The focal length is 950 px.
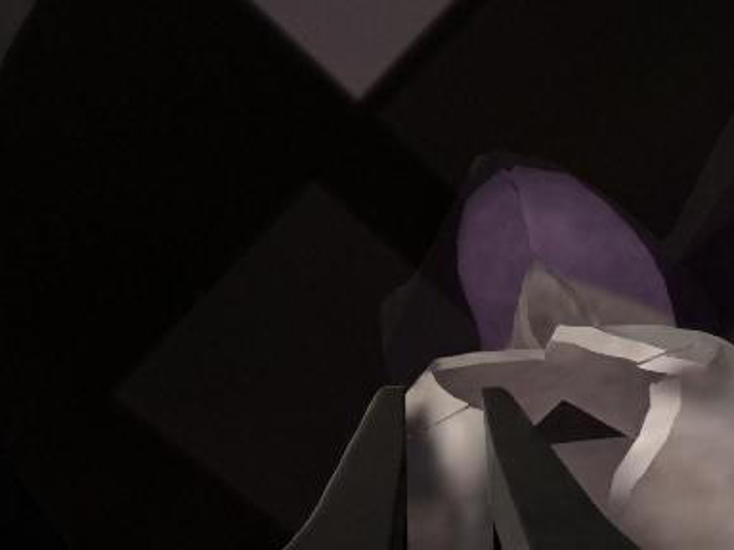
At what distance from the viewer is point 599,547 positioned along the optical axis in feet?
0.255

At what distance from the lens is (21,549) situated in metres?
0.194

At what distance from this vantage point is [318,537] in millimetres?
81

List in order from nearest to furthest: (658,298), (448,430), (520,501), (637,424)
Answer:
(520,501), (448,430), (637,424), (658,298)

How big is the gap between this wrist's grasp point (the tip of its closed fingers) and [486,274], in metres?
0.059

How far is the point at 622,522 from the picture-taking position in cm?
11.6

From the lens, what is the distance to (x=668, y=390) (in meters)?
0.117

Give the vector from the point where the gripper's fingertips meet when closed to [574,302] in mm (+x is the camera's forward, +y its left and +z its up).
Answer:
(45, -27, 14)

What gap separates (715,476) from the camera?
0.381 ft

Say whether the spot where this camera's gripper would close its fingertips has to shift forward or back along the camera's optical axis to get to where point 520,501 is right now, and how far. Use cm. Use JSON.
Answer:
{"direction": "back", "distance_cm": 3.4}

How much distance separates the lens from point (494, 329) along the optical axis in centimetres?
18.1

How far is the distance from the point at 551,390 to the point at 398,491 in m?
0.063

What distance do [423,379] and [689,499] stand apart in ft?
0.118

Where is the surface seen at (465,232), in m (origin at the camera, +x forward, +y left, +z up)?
(0.175, -0.018, 0.008)

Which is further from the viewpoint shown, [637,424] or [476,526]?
[637,424]

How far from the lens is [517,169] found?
0.561ft

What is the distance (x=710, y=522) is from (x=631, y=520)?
10mm

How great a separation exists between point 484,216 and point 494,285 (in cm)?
1.4

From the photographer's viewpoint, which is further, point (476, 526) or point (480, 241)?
point (480, 241)

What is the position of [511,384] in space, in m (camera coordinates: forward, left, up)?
(0.139, -0.021, -0.016)

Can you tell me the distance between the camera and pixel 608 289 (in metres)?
0.173

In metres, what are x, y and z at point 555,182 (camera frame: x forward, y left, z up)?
(0.170, -0.034, 0.017)

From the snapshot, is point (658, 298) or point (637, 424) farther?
point (658, 298)

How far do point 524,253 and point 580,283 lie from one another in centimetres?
1.2

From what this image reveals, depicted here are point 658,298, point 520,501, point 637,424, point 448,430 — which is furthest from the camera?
point 658,298
